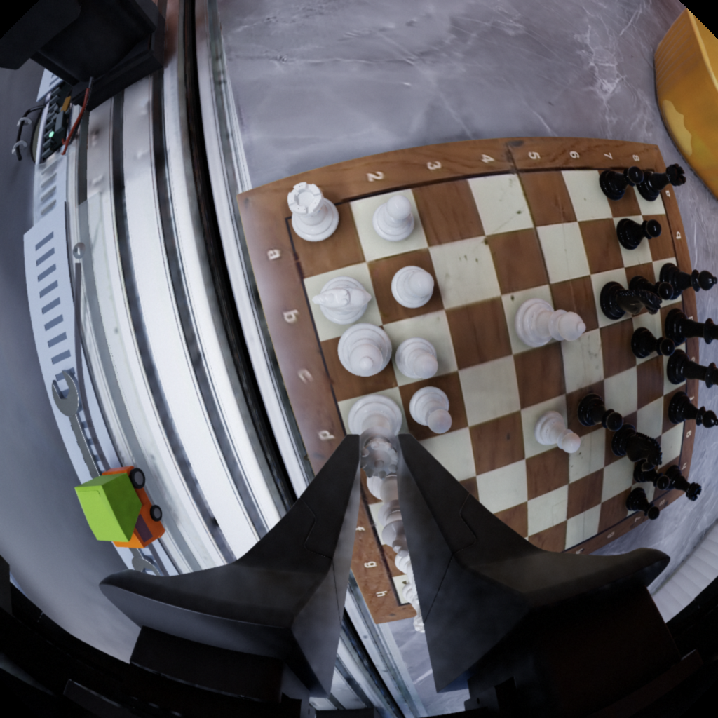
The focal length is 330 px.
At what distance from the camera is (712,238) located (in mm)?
131

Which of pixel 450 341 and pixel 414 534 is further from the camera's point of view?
pixel 450 341

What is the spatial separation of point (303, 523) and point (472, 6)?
26.8 centimetres

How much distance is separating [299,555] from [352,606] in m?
0.20

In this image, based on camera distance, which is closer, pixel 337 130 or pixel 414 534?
pixel 414 534

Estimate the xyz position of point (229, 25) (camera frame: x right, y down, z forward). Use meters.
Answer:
(-0.078, -0.200, 0.115)

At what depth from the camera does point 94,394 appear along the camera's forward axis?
0.14 m

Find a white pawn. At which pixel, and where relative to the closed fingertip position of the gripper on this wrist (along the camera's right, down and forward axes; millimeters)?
(408,286), offset (12, -53, 8)

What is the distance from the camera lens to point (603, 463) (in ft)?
0.46

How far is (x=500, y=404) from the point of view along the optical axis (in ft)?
0.44

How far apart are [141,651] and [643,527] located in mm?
298

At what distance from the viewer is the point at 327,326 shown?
0.13m

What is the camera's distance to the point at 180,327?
14.8cm

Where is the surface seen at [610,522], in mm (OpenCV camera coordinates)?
(156, 101, 146)

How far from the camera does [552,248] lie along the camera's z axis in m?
0.12

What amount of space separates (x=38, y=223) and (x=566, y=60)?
0.35m

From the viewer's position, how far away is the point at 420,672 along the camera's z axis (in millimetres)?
185
